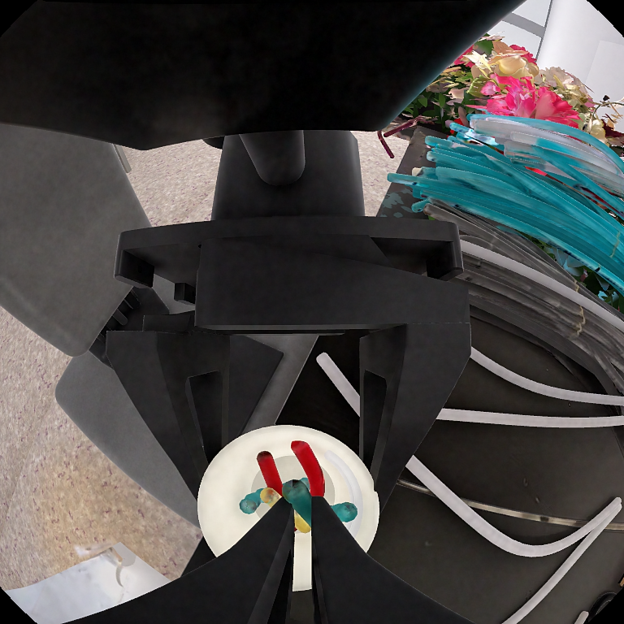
The large pink artificial flower at (548, 109) from the curved white pipe cleaner at (427, 482), distance? Answer: That's roughly 0.259 metres.
The surface at (197, 465) from the surface at (617, 250), distance? Answer: That's roughly 0.248 metres.
The surface at (337, 253) from the surface at (594, 170), distance? Answer: That's roughly 0.185 metres.
The surface at (608, 418) from the surface at (77, 405), distance? Answer: That's roughly 0.720 metres.
Estimate the distance between the camera and the curved white pipe cleaner at (427, 482). Answer: 0.115 metres from the camera.
